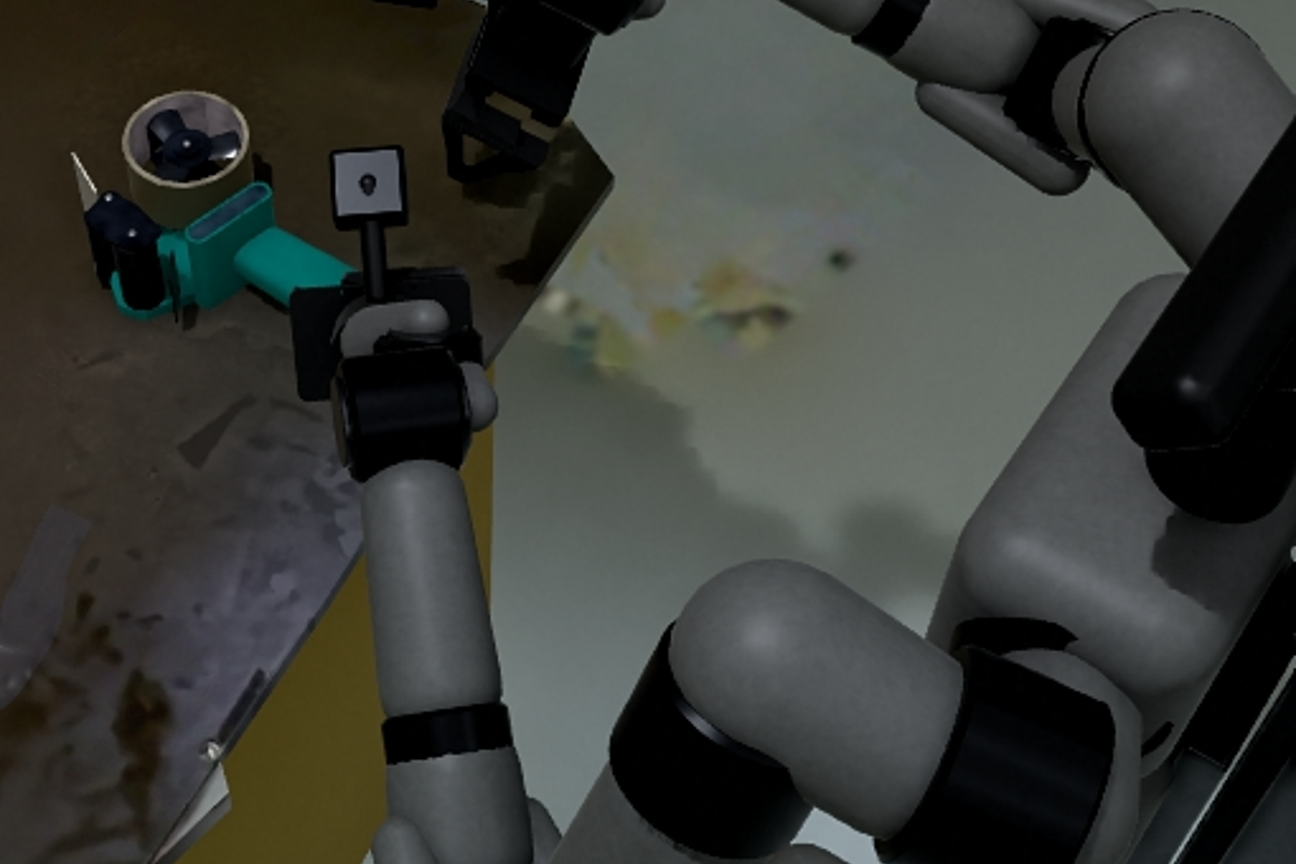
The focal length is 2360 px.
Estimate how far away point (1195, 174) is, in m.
1.048
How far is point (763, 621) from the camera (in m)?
0.908
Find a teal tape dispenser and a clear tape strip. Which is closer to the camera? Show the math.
Teal tape dispenser: at (161, 255), depth ≈ 160.1 cm
Clear tape strip: at (24, 654), depth ≈ 144.5 cm
Comparison: 144.5 < 160.1
Answer: clear tape strip
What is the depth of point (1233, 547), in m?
0.955
